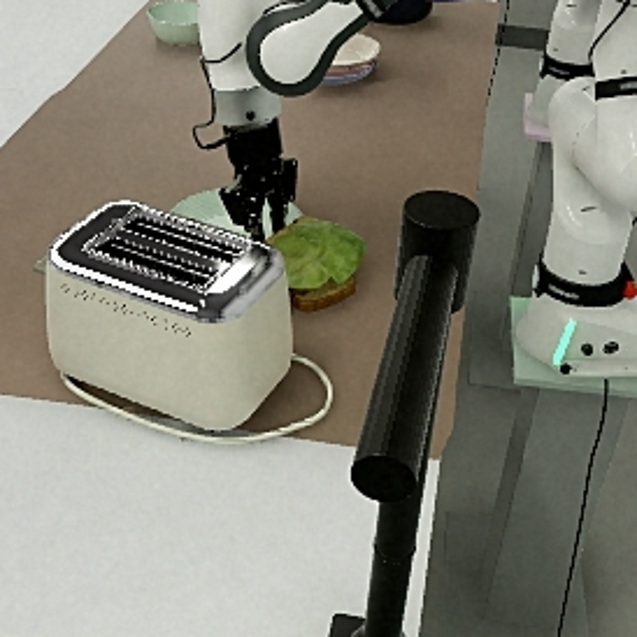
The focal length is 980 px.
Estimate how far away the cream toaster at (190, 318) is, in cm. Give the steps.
Actual size ~ 29.9 cm
Endpoints: (39, 262), (290, 355)
Size in the image = sqrt((290 - 39)**2 + (355 - 262)**2) = 268 px
Distance from the camera = focal length * actual size / size in the image = 980 * 29.9 / 268 = 109.3 cm
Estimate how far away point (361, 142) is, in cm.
171.4
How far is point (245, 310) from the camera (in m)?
1.031
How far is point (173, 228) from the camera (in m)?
1.129
